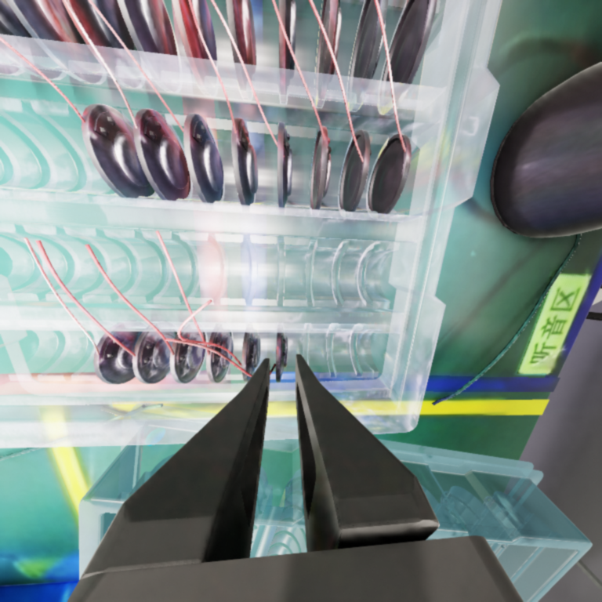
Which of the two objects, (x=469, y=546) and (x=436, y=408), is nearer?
(x=469, y=546)

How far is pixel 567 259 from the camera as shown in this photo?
14.9 cm

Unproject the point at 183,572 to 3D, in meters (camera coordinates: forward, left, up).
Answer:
(0.028, 0.018, -0.042)

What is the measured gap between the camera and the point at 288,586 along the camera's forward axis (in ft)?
0.092

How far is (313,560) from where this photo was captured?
0.030 meters

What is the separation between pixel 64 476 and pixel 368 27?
401mm

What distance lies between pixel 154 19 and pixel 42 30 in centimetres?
4.5

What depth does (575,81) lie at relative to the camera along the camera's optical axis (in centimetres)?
10.1

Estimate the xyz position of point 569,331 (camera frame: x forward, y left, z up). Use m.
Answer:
(0.169, -0.251, -0.029)

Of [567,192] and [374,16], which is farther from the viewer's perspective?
[567,192]

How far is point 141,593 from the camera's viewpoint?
0.087 feet

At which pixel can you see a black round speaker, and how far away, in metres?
[281, 361], 0.111 metres

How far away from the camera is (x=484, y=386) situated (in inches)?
7.01

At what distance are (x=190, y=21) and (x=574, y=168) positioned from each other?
19.9 centimetres

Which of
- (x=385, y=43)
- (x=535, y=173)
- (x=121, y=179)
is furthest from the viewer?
(x=535, y=173)

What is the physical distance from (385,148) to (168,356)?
187 mm

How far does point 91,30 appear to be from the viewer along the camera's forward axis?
0.074 metres

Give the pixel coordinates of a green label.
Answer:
(553,337)

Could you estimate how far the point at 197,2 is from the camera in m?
0.074
